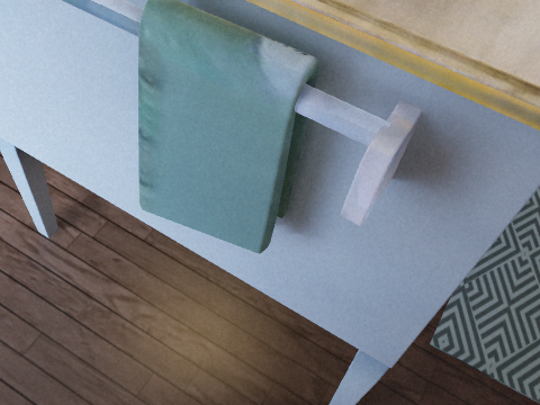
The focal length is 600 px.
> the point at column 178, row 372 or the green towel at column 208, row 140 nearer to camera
The green towel at column 208, row 140.
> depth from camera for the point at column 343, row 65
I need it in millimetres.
512 millimeters.
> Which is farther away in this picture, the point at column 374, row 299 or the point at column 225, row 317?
The point at column 225, row 317.
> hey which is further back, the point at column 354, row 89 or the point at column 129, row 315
The point at column 129, row 315.
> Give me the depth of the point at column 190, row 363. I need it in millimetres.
1169 millimeters.
